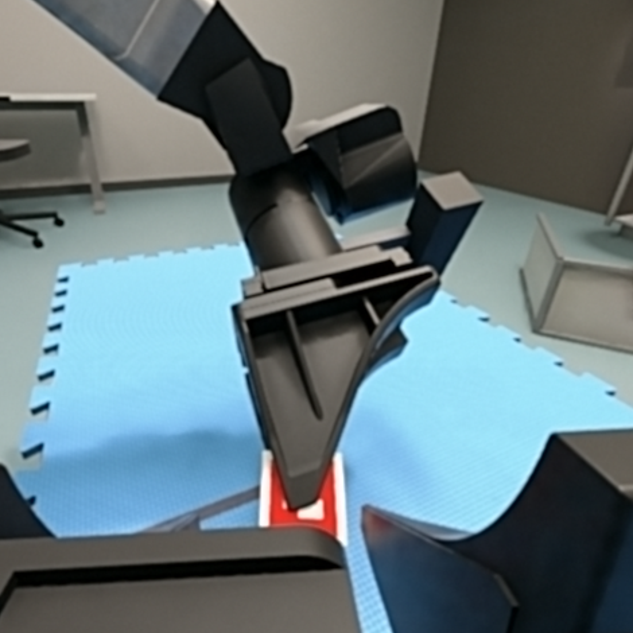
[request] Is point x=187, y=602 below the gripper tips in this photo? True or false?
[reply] True
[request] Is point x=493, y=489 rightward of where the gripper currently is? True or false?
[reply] True
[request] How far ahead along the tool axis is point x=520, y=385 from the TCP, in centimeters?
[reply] 25.2 cm
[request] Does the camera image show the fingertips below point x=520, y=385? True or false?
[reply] True
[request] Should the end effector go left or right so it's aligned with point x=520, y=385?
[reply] Right
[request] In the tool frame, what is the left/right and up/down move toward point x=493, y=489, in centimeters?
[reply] Right 17.7 cm; down 12.8 cm
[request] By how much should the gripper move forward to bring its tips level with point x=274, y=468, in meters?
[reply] 0.019 m
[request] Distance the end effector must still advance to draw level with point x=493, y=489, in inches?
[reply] 5.1 in
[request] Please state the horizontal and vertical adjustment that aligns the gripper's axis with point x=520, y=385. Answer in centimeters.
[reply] Right 27.5 cm; down 11.4 cm
